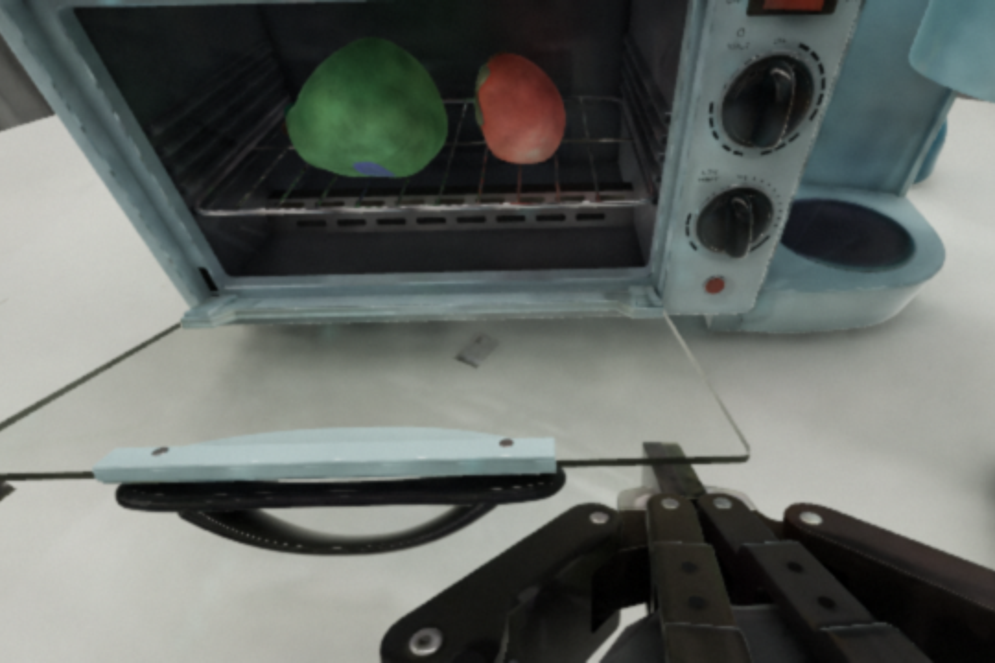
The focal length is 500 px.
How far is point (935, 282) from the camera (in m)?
0.342
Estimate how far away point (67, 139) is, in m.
0.560
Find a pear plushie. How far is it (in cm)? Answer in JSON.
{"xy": [338, 113], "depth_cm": 23.6}
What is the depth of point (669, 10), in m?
0.227
